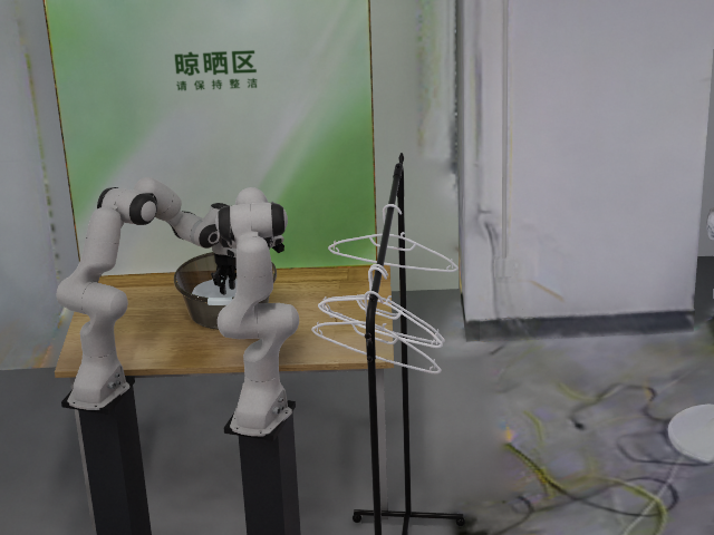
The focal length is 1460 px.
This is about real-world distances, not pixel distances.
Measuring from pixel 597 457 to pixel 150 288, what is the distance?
6.055ft

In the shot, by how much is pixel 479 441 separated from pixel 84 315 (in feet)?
5.35

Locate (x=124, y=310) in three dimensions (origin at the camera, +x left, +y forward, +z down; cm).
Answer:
(75.2, 473.0, 13.9)

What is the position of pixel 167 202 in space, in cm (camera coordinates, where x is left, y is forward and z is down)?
(63.2, 489.2, -21.8)

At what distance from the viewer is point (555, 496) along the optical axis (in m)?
5.48

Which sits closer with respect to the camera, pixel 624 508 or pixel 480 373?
pixel 624 508

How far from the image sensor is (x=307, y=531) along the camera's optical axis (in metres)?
5.35

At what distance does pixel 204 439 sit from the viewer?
5.90 meters

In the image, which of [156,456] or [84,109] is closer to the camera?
[84,109]

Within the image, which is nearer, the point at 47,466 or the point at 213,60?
the point at 213,60

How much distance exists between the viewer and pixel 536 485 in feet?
18.18

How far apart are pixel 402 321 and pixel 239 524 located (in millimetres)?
1066

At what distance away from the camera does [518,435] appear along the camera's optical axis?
229.78 inches

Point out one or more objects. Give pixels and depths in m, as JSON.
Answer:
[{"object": "black clothes rail", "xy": [370, 347], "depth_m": 3.859}]

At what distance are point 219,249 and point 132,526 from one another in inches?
40.18

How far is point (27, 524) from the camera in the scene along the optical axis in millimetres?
5457

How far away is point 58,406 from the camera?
242.49 inches

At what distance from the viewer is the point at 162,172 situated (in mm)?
5453
